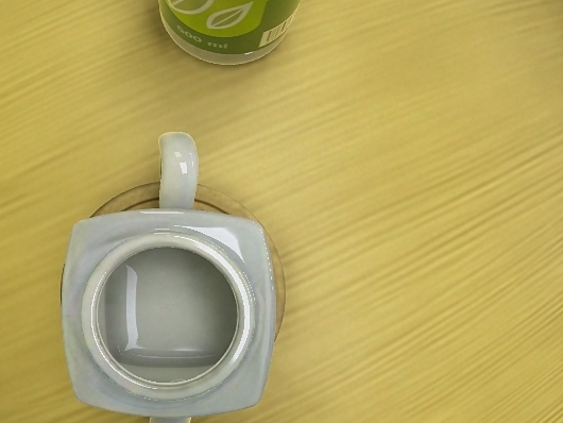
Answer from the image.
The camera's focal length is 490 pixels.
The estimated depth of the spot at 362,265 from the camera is 224 millimeters.
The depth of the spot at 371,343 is 221 millimeters.
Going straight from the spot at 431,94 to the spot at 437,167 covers 38 millimeters.
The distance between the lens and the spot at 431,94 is 241 millimeters.
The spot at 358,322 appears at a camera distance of 221 millimeters.
